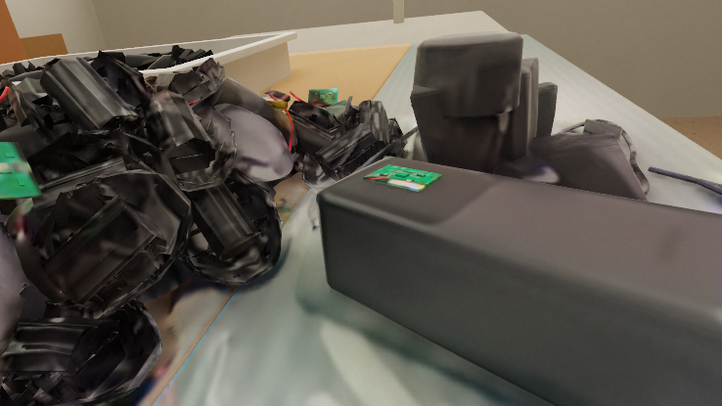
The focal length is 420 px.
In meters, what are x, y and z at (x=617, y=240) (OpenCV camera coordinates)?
(0.071, 0.011, 0.127)

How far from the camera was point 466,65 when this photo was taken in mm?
189

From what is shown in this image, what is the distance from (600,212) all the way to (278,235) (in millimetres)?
130

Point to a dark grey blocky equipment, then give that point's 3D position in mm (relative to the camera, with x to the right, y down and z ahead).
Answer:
(486,88), at (53, -49, 192)

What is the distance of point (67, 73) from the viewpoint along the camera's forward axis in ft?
0.580

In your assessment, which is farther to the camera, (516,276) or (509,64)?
(509,64)

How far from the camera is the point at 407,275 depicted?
0.148 meters

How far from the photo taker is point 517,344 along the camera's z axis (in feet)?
0.423

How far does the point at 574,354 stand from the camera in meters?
0.118

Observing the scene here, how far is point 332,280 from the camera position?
180 mm

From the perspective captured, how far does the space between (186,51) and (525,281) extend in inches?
27.04

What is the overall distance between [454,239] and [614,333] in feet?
0.148

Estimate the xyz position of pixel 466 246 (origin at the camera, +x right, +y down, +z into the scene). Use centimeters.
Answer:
(3.0, 1.3, 12.9)

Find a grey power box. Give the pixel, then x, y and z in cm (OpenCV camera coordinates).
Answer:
(542, 280), at (4.7, 2.0, 11.6)

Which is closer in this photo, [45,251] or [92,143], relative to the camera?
[45,251]

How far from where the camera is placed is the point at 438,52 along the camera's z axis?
0.193 m

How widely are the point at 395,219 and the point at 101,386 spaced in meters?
0.114

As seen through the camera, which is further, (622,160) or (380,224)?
(622,160)

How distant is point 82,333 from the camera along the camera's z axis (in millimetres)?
127
